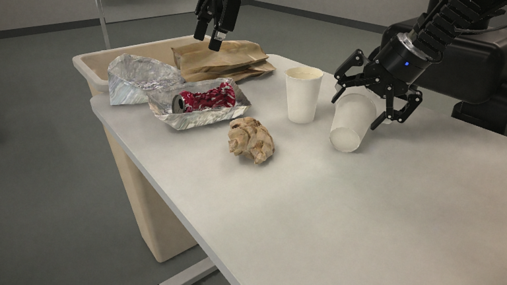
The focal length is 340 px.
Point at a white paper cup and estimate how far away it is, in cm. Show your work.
Pixel: (351, 130)
Edge pixels: (335, 113), (366, 131)
Span in pixels = √((366 - 335)² + (131 - 113)²) = 36 px
Real span ≈ 6.6 cm
Distance = focal length × real span / span in pixels = 340 × 6.6 / 36 = 62.3 cm
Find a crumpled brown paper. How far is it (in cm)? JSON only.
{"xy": [242, 142], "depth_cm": 57.0}
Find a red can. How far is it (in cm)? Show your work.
Pixel: (191, 100)
Edge pixels: (172, 101), (235, 93)
Span in pixels = √((235 - 172)² + (101 - 93)²) = 64 px
Real span ≈ 13.6 cm
Distance = focal length × real span / span in pixels = 340 × 13.6 / 64 = 72.2 cm
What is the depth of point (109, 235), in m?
1.46
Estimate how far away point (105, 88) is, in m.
0.87
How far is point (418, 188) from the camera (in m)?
0.53
